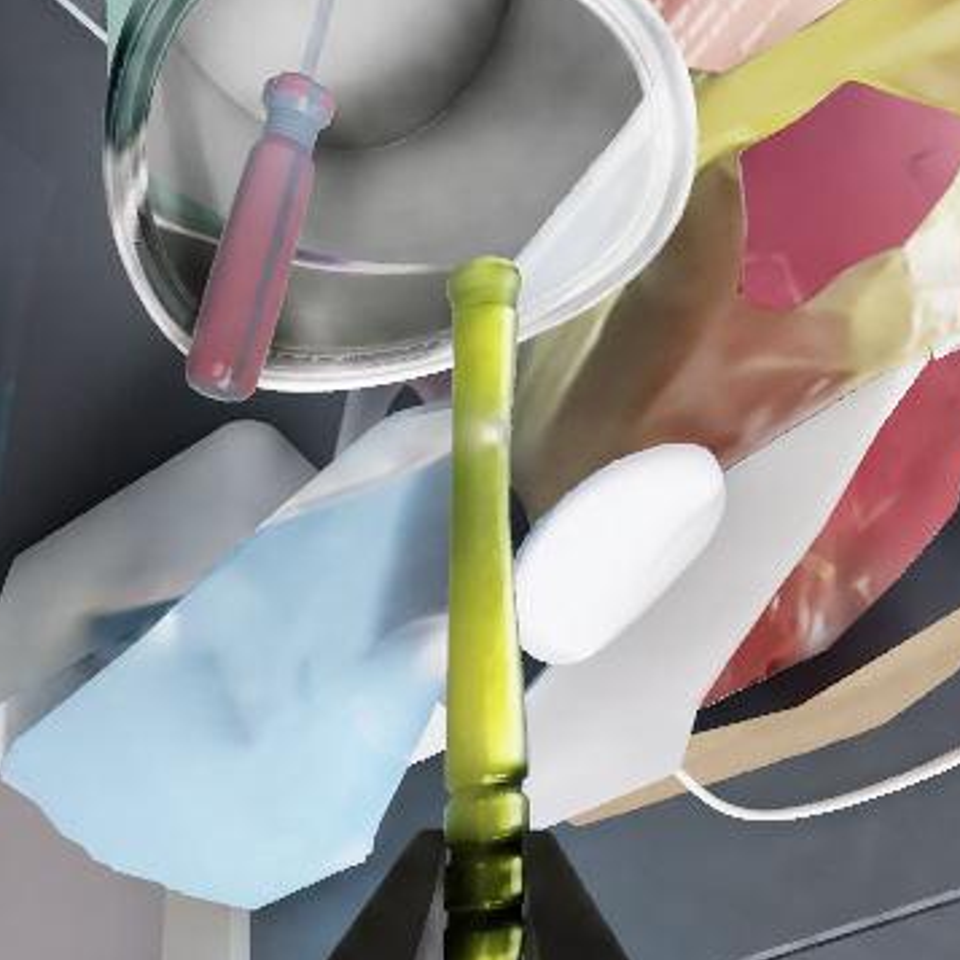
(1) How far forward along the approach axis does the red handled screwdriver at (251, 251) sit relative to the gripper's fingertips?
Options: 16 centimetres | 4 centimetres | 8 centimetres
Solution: 8 centimetres
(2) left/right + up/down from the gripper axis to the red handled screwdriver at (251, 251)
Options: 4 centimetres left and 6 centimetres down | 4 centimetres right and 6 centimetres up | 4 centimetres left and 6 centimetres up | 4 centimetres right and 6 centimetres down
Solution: 4 centimetres left and 6 centimetres up
